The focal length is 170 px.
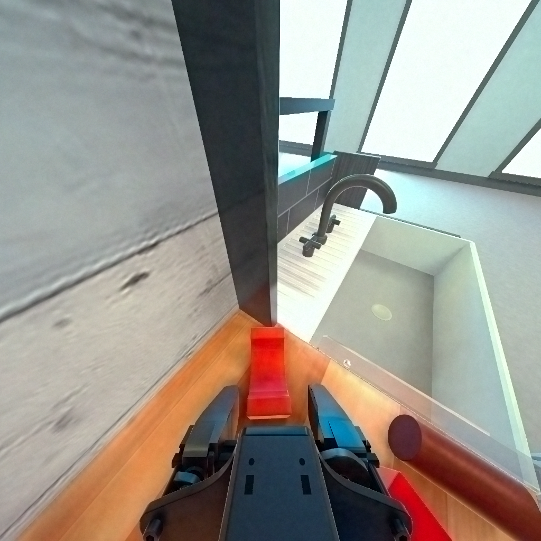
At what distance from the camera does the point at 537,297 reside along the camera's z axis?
89.4 centimetres

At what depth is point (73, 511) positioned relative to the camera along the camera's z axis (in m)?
0.100

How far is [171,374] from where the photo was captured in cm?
14.6

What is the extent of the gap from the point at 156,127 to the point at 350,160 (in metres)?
0.380

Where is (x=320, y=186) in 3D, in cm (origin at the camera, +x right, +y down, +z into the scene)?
(10.2, -17.0, 33.9)

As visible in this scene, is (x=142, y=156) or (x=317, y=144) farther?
(x=317, y=144)

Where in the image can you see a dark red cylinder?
[431, 454]

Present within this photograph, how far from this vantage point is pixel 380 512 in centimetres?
6.3

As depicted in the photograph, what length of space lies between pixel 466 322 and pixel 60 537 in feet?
1.337

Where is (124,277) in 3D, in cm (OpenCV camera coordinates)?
(-7.1, 0.3, 8.1)

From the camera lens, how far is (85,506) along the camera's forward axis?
0.332 ft

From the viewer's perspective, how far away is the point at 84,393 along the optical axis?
90 millimetres

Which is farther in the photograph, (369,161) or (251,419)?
(369,161)

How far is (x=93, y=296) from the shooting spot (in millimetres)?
74

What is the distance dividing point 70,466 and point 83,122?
0.184 m

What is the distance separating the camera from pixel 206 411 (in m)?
0.099

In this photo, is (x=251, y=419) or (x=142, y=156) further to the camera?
(x=251, y=419)
